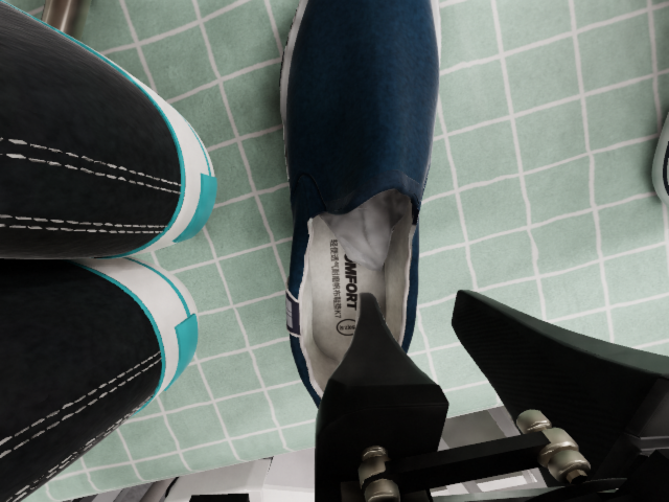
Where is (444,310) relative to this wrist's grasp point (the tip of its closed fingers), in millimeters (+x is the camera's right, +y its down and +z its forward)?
(49, 20, 72)

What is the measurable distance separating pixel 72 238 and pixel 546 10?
0.895 ft

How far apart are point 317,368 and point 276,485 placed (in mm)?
195

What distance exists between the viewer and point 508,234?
183 mm

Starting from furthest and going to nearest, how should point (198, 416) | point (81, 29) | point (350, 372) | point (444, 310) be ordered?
point (198, 416) > point (444, 310) > point (81, 29) > point (350, 372)

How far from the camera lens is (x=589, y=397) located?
63mm

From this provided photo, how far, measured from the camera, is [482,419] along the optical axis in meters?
0.389

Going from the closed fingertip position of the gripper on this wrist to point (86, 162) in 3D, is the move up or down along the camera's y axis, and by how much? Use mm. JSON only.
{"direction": "up", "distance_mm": 47}

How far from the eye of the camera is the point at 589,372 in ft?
0.207

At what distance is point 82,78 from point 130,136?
0.015 m

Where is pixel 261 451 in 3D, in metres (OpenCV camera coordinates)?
(-0.066, 0.181, 0.221)

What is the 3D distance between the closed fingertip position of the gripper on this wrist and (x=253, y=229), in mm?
128

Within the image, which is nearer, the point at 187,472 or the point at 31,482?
the point at 31,482

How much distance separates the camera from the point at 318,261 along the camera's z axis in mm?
167

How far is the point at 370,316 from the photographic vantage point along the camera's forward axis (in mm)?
88

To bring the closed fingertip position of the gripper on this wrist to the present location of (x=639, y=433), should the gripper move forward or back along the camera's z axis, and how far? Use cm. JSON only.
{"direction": "back", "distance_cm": 6.6}

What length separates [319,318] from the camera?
0.174 metres

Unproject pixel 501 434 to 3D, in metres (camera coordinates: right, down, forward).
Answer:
(0.251, 0.276, 0.367)

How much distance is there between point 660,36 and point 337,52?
0.219 m

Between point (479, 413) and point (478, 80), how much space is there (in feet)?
1.532

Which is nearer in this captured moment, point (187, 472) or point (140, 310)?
point (140, 310)

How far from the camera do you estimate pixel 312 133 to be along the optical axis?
12.3cm

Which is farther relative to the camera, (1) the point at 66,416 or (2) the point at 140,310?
(2) the point at 140,310

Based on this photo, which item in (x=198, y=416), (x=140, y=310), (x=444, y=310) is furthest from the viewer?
(x=198, y=416)

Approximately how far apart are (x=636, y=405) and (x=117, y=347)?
136 millimetres

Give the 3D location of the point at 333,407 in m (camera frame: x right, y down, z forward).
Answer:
(0.000, 0.029, 0.045)

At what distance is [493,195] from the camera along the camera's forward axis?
178 millimetres
